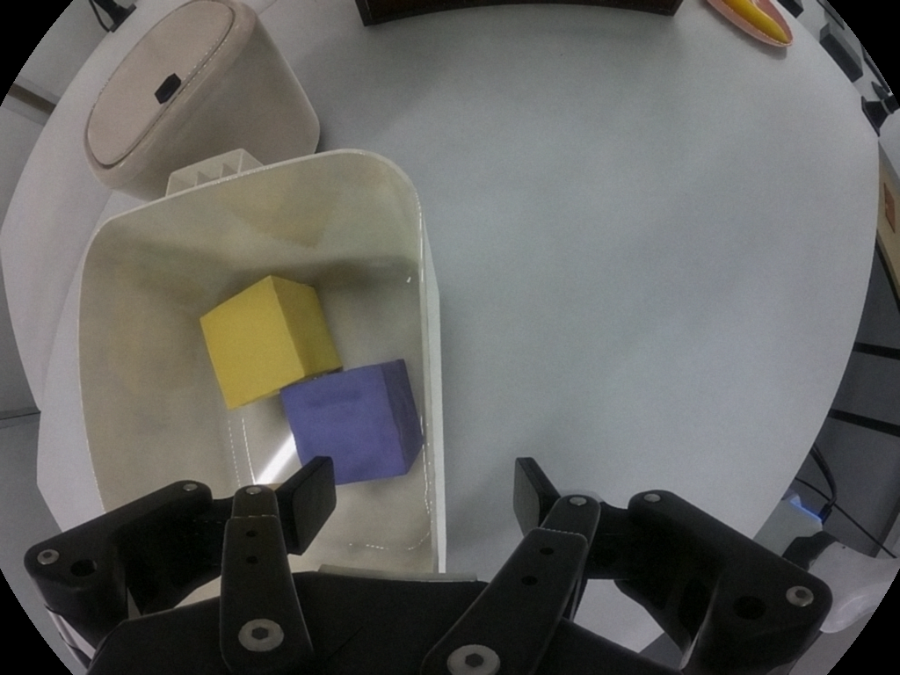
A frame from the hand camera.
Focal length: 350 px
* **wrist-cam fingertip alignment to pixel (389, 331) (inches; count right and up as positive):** [-1.2, 2.4]
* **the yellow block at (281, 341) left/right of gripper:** left
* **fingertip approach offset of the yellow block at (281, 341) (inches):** 1.7
